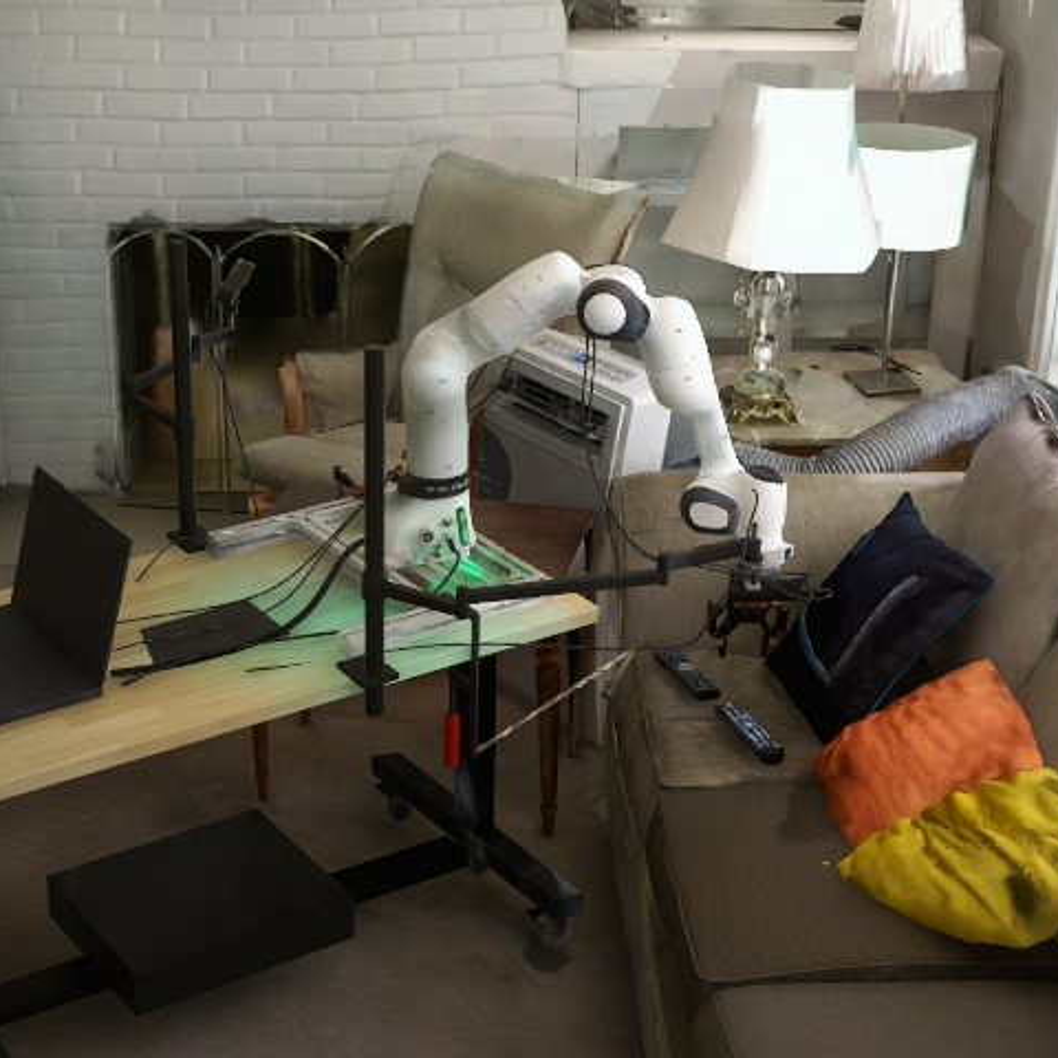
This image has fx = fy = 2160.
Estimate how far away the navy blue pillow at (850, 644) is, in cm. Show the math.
True size ≈ 39.8 cm
Edges: (794, 705), (945, 542)
Size in pixels = √((945 − 794)² + (705 − 542)²) = 222 px
Distance from the camera = focal length × true size ÷ size in pixels = 2160 × 39.8 ÷ 222 = 387.2 cm
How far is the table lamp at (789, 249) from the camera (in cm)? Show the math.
True size ≈ 40.4 cm
Edges: (676, 207), (850, 272)
Size in pixels = √((850 − 676)² + (272 − 207)²) = 186 px
Distance from the camera = focal length × true size ÷ size in pixels = 2160 × 40.4 ÷ 186 = 469.2 cm
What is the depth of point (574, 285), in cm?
363.8
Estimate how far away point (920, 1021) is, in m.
3.064
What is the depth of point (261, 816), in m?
4.106
